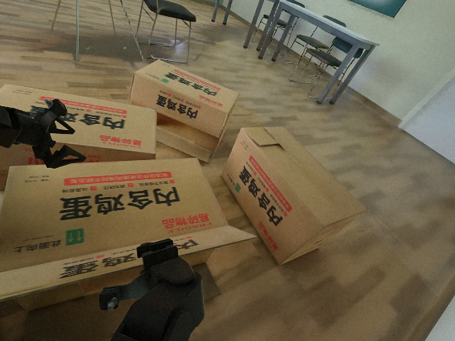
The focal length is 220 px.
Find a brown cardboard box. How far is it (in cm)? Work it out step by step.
Position in the image: (185, 99)
Edge pixels: (130, 89), (225, 129)
Size in pixels = sqrt((225 - 130)^2 + (129 - 89)^2) = 103 px
True size ≈ 62.1 cm
Distance from the camera = focal length * true size / size in pixels = 220 * 62.1 / 103 = 132.6 cm
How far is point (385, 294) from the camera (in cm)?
112.1
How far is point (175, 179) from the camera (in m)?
0.817
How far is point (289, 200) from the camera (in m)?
0.938
